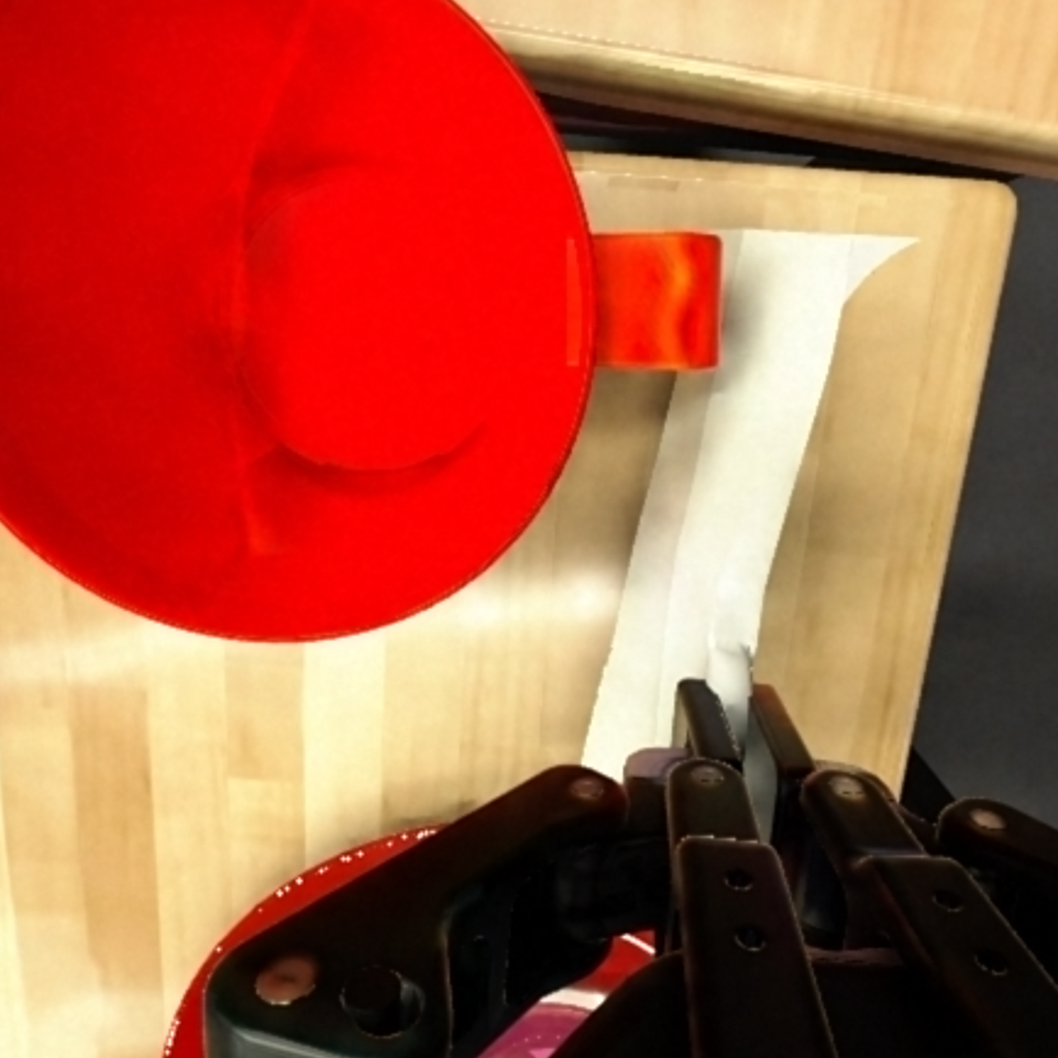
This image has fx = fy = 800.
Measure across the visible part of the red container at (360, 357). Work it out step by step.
Physical size ≈ 13.6 cm
Opposite edges: (23, 544), (484, 29)
Apparent size = √((484 − 23)² + (544 − 29)²) = 691 px
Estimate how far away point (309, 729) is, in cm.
26.8
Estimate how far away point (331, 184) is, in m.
0.22
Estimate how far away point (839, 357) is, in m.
0.24
